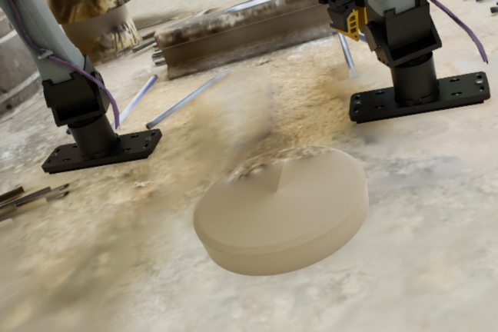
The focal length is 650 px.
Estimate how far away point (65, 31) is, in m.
1.466
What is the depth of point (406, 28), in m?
0.873
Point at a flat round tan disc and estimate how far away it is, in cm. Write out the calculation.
Position in the image: (329, 187)
Opposite edges: (199, 238), (366, 183)
Size in the image = √((366 - 199)² + (238 - 183)²) = 176 px
True size ≈ 20.4 cm
Depth = focal length · true size / size in the image = 650 · 20.4 / 176 = 75.3 cm
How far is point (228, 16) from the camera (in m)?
1.246
